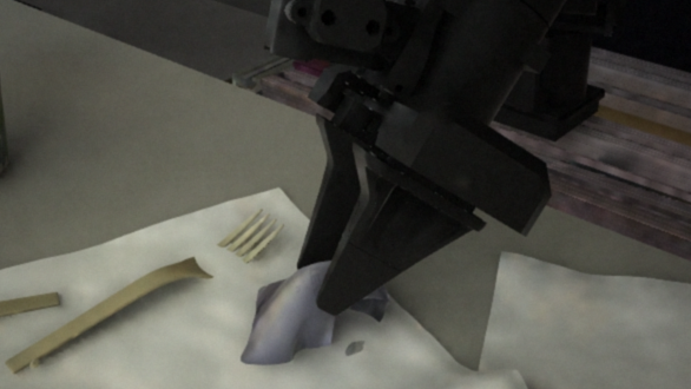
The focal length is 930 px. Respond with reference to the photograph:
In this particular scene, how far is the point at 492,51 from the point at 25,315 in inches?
9.95

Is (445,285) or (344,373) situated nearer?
(344,373)

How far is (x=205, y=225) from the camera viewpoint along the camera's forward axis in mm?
508

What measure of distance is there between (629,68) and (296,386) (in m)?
0.47

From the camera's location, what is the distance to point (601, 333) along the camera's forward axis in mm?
425

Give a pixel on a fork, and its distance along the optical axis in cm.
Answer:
(145, 283), 45.2 cm

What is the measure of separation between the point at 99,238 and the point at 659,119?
1.511 feet

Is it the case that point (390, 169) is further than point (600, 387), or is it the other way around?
point (600, 387)

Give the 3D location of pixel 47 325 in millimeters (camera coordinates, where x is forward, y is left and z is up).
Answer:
(443, 140, -62)

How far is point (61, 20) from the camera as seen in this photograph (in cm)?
79.6

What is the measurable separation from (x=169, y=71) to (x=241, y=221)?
0.23 m

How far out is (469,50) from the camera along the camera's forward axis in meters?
0.39

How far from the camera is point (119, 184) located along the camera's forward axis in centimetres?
55.9

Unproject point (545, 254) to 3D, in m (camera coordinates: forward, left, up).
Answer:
(0.483, -0.105, -0.031)

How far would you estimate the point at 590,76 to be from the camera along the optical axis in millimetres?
770

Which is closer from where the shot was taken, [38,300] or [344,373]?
[344,373]

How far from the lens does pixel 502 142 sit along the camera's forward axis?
1.095ft

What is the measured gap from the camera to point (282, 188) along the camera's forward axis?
0.55 m
